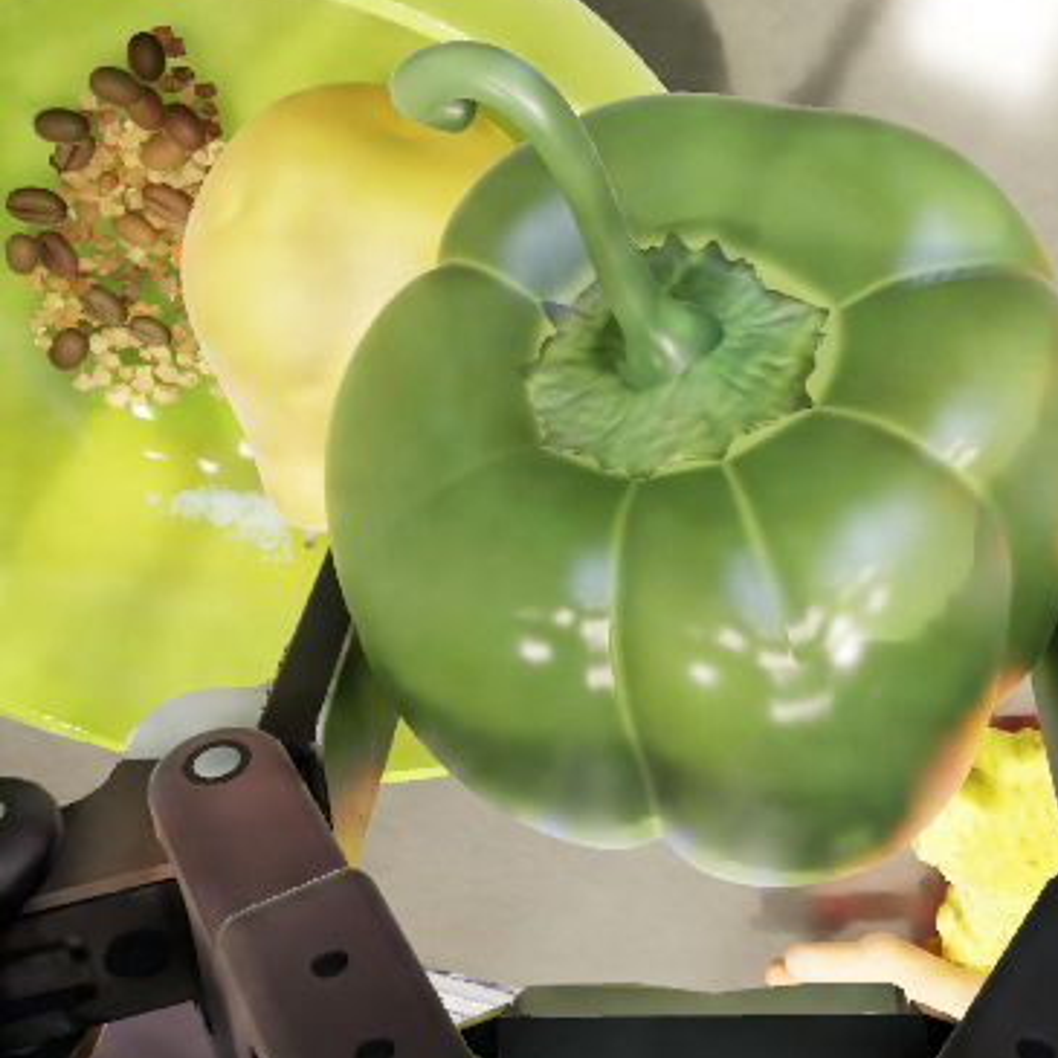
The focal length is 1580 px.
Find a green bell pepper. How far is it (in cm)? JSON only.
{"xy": [694, 566], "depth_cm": 13.5}
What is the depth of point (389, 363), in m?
0.155
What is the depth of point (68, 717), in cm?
32.2
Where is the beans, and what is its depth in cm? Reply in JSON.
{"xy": [184, 134], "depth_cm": 32.7}
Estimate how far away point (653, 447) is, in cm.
15.1
